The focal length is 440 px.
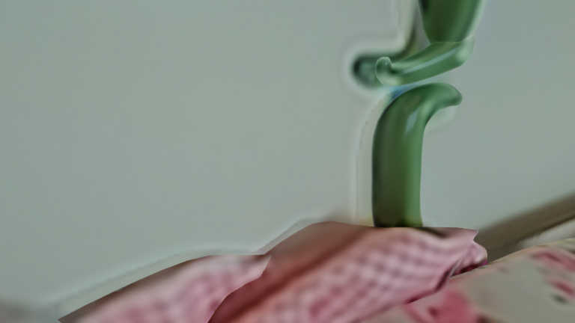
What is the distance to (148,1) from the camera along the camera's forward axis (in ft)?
0.331

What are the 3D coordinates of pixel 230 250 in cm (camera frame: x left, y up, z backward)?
(1.8, -2.8, -13.9)

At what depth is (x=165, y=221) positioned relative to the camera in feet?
0.401

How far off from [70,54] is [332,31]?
73mm

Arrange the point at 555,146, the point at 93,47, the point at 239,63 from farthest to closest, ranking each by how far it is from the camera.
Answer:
the point at 555,146 > the point at 239,63 > the point at 93,47

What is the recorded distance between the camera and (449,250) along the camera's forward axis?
0.149 m

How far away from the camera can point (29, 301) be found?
0.354 feet

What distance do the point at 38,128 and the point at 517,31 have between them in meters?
0.187

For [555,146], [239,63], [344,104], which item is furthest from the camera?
[555,146]

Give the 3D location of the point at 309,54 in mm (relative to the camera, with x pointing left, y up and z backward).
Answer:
(-7, 32, -131)

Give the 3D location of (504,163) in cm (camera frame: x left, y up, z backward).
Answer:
(-11.0, -0.1, -22.2)

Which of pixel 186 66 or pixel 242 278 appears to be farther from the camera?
pixel 242 278

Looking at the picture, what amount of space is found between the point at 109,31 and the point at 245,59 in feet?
0.117

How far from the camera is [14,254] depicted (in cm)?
10.2

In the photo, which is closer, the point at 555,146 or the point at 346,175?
the point at 346,175

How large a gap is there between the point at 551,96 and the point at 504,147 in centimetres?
4.1

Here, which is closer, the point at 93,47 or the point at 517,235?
the point at 93,47

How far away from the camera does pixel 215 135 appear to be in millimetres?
122

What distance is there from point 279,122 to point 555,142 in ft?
0.633

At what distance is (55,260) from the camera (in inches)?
4.26

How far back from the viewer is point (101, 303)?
0.352 ft

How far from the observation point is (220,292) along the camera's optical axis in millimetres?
127
